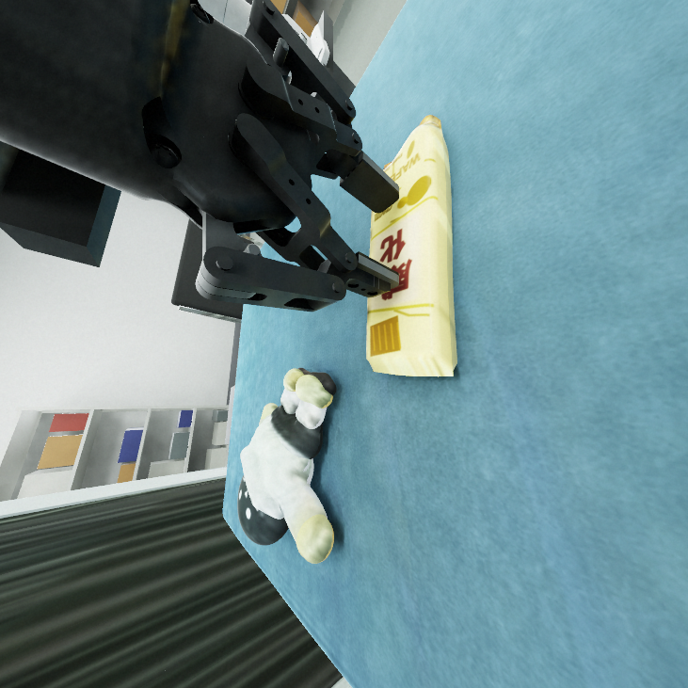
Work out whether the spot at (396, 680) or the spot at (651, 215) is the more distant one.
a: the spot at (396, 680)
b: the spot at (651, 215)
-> a
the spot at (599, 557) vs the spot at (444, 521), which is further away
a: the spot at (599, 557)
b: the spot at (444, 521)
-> b
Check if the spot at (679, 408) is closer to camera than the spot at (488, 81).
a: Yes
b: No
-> a
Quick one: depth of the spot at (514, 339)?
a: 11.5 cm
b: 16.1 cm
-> a
